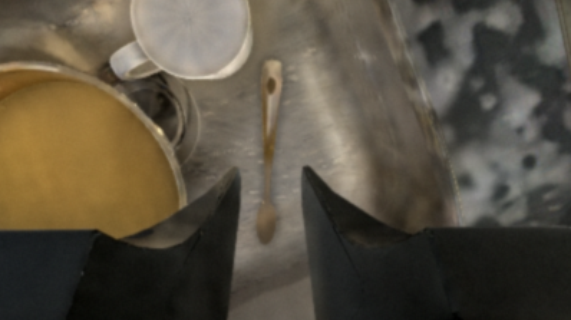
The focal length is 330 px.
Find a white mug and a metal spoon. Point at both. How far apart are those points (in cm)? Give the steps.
White mug: pixel (197, 30), depth ≈ 23.3 cm
Metal spoon: pixel (274, 79), depth ≈ 31.8 cm
Gap in the image plane ≈ 5.2 cm
Depth gap = 31.8 - 23.3 = 8.5 cm
Total distance = sqrt(gap in the image plane^2 + depth gap^2) = sqrt(5.2^2 + 8.5^2) = 10.0 cm
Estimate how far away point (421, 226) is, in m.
0.236
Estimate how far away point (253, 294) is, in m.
0.343
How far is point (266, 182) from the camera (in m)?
0.340
